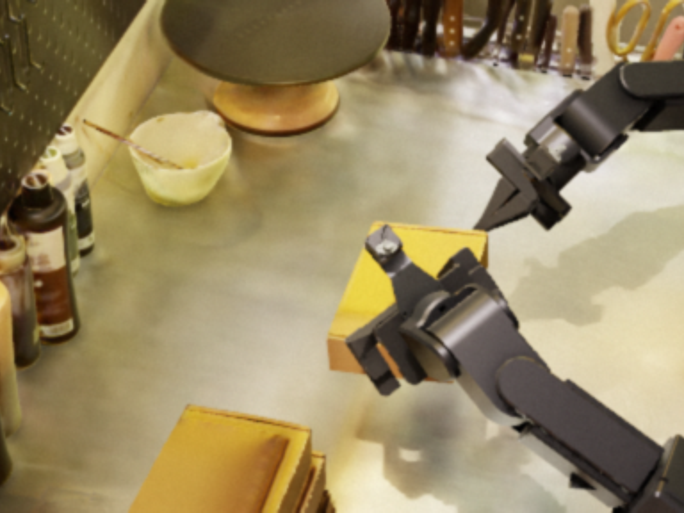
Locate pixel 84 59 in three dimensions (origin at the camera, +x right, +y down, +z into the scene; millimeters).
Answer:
(-293, -224, 1768)

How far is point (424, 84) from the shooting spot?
2.13 meters

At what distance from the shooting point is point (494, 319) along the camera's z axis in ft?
4.26

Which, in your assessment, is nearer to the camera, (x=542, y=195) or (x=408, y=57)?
(x=542, y=195)

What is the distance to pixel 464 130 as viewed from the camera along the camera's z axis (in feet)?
6.72

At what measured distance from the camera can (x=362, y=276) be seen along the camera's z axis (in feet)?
5.13

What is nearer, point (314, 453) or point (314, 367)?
point (314, 453)

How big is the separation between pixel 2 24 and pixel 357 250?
53.0cm

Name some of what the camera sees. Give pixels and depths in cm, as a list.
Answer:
- long black knife (494, 16): 213.2 cm
- dark brown knife (414, 9): 216.0 cm

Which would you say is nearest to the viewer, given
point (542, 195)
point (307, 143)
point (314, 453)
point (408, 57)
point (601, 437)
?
point (601, 437)

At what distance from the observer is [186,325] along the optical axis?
68.66 inches

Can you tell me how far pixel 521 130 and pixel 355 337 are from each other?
2.393 ft

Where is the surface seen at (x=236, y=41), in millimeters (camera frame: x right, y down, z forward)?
(-134, -271, 1959)

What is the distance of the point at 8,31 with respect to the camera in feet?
5.04

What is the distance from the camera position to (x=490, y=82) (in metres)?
2.14

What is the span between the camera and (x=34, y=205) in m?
1.60

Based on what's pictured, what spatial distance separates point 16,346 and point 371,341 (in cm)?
45.1

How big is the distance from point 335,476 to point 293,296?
280mm
